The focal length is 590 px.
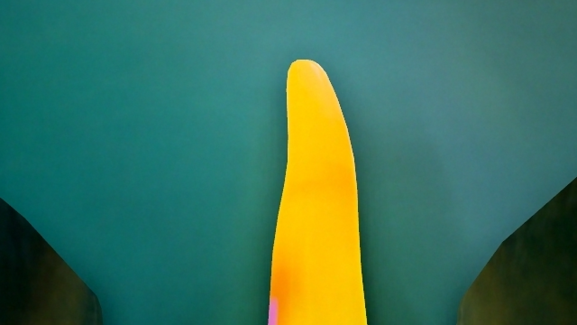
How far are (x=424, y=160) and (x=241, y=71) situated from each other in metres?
0.047

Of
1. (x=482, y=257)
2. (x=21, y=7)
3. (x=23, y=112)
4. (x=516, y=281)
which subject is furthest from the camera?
(x=21, y=7)

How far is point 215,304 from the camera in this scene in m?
0.104

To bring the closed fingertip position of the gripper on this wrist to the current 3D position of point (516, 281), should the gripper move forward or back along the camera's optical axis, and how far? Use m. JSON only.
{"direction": "back", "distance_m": 0.023}

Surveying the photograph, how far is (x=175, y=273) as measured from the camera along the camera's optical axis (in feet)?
0.354

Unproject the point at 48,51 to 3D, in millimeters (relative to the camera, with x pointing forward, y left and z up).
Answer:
(141, 57, 27)

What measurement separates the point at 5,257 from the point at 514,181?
9.6 centimetres

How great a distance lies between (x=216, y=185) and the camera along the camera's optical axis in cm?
11.9

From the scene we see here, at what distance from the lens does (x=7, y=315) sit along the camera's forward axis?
61 millimetres

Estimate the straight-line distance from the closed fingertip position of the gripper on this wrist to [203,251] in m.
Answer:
0.027

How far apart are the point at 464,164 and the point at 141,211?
0.216 ft

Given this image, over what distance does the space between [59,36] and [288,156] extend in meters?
0.074

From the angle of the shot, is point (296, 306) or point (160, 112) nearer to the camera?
point (296, 306)

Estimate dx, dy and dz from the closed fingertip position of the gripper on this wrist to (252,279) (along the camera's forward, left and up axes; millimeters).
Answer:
(20, 4, -3)

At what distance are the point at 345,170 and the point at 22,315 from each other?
55 millimetres

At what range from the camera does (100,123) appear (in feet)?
0.421

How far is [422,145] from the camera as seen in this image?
0.411 ft

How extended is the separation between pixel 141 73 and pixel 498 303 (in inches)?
3.80

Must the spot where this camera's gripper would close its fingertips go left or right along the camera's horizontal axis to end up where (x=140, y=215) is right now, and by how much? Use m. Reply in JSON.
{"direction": "left", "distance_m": 0.026}

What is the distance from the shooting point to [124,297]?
10.5 centimetres

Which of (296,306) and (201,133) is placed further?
(201,133)

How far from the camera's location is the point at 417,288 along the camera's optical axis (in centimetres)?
10.6

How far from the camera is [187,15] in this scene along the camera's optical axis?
149 millimetres

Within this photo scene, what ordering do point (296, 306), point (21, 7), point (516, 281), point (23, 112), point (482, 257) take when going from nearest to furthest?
point (516, 281) < point (296, 306) < point (482, 257) < point (23, 112) < point (21, 7)

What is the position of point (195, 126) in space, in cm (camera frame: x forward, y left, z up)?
(12.8, 2.0, 0.8)

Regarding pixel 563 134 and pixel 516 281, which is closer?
pixel 516 281

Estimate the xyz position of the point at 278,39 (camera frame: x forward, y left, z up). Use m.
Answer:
(0.144, 0.003, 0.030)
